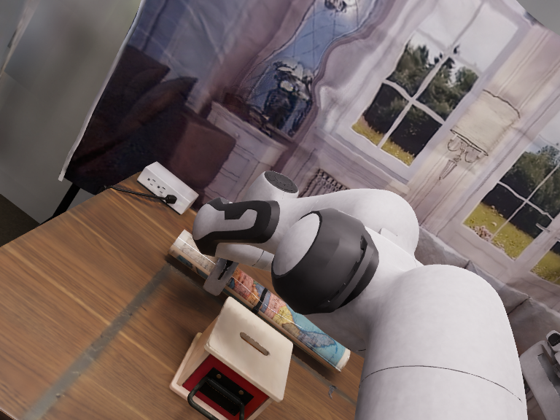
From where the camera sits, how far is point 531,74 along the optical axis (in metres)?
1.022

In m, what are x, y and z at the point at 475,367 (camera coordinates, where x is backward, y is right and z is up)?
(-0.291, 0.120, -0.096)

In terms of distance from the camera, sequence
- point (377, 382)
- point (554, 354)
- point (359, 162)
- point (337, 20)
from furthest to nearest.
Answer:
point (359, 162) → point (337, 20) → point (554, 354) → point (377, 382)

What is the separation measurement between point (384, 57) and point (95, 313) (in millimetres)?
789

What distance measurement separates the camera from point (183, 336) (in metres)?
0.870

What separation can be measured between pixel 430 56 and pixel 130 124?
74.1 cm

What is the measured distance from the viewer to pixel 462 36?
101.7 centimetres

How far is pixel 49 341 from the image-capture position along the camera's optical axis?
2.244 feet

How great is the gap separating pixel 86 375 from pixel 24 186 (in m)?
1.688

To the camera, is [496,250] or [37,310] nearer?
[37,310]

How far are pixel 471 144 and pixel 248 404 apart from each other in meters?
0.753

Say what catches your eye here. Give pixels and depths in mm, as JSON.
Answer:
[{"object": "white power outlet box", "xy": [165, 182], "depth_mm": 1169}, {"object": "light wooden box", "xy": [227, 335], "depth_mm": 768}]

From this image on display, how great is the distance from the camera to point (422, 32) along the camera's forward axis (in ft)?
3.376

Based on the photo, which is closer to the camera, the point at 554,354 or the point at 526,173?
the point at 554,354

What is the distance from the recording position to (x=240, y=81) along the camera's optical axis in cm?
115.0

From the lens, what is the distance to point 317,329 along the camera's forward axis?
1.038m

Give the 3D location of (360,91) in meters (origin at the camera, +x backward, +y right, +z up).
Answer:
(-1.089, 0.185, 0.272)

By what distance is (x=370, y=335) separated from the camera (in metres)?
0.357
